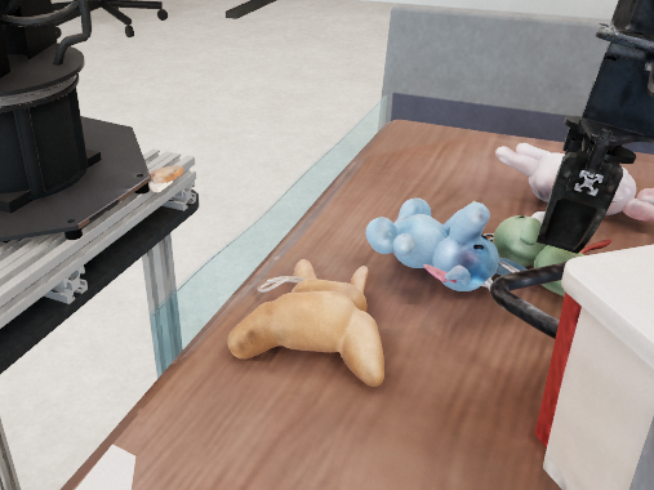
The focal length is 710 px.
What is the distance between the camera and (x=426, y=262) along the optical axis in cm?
41.4

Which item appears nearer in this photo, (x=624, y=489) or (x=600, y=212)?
(x=624, y=489)

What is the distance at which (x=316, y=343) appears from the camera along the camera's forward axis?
349 millimetres

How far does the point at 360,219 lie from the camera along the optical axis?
0.484 m

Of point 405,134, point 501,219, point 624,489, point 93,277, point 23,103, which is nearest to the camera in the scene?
point 624,489

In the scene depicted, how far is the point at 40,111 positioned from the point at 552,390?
322 millimetres

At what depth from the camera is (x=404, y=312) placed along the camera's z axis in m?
0.394

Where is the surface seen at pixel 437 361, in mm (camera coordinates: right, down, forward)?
(55, 58, 359)

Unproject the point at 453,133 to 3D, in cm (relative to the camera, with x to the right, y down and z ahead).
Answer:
(10.8, -9.6, 62.0)

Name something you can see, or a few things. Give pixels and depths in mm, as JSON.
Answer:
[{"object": "orange stuffed toy", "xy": [325, 306], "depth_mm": 348}, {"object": "blue stuffed elephant toy", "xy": [475, 264], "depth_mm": 394}, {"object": "pink stuffed toy", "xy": [626, 187], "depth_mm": 481}]

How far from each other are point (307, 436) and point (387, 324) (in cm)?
9.3

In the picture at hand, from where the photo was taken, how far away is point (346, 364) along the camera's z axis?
347 millimetres

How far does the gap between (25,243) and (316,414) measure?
218 millimetres

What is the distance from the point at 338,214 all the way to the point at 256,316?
0.508 ft

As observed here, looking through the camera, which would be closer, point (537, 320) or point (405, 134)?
point (537, 320)

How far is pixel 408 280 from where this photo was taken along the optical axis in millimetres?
421

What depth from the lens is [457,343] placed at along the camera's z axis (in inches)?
14.64

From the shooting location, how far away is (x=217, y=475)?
0.292m
